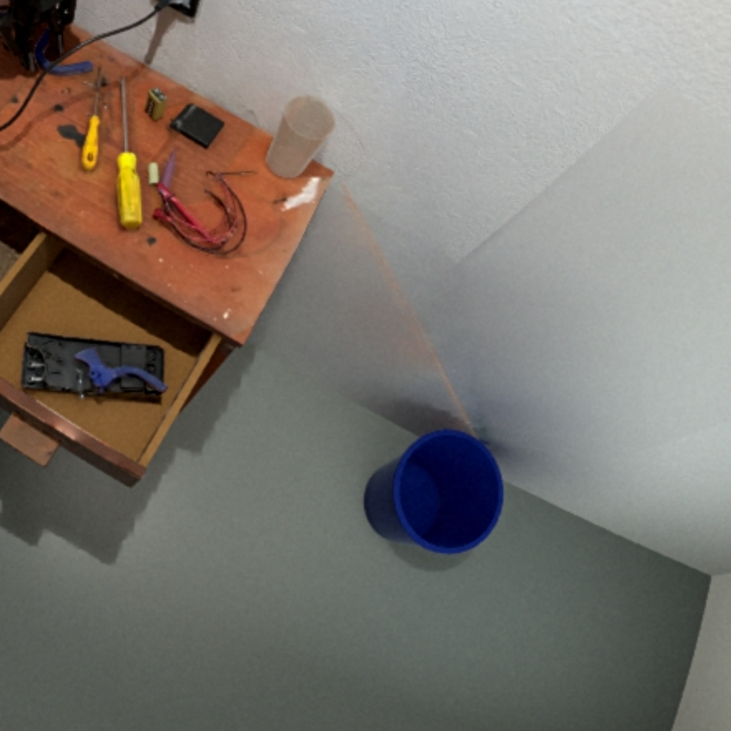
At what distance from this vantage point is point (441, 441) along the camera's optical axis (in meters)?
1.501

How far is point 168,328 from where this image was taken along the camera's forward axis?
0.894 meters

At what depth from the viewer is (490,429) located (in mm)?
1504

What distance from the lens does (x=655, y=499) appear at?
5.127 feet

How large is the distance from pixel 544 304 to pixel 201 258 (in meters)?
0.547

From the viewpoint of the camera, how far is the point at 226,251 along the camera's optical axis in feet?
2.631

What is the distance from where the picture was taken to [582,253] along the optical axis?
900mm

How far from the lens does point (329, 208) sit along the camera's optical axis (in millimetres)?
1008

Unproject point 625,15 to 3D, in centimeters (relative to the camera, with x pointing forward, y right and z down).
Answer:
(56.6, 27.8, -33.0)

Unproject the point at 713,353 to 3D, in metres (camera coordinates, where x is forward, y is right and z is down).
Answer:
(0.994, 0.571, 0.013)

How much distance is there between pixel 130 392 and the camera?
0.811 meters
